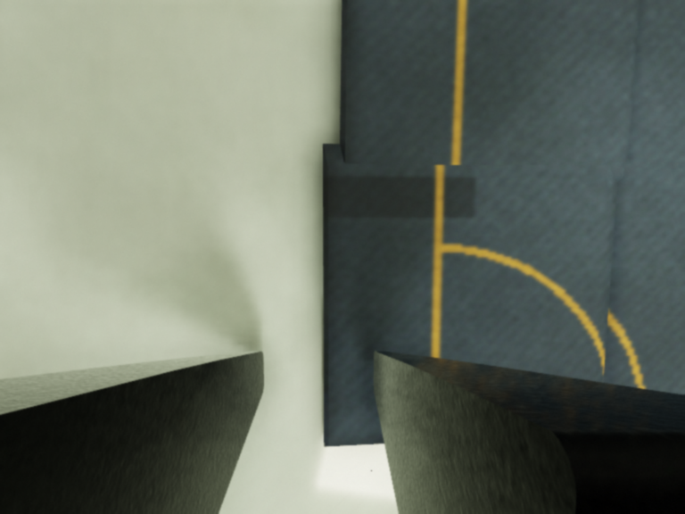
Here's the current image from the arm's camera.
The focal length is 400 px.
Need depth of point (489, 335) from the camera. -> 10.9 cm.
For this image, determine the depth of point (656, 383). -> 11.6 cm.
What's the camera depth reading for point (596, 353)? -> 11.3 cm.
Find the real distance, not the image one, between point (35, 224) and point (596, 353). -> 15.5 cm.
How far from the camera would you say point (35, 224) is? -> 10.0 cm.
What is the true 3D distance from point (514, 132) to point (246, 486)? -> 12.2 cm.
